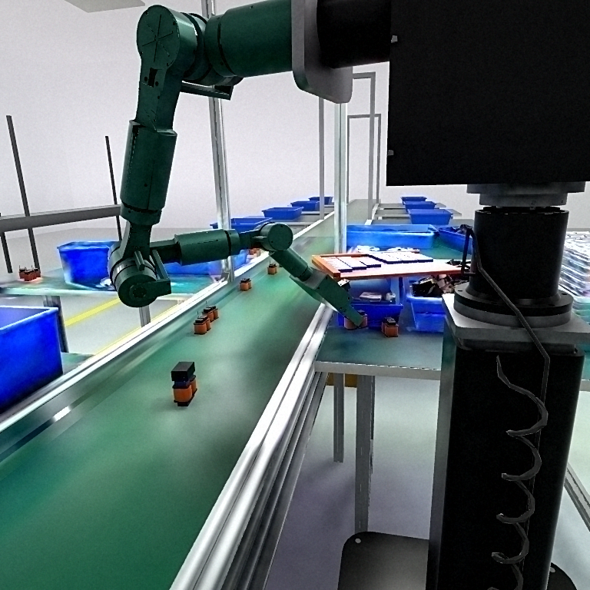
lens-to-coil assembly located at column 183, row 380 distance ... 0.746 m
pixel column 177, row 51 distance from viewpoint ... 0.528 m
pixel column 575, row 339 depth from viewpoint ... 0.466 m
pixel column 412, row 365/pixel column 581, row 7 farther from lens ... Pixel column 412, row 365
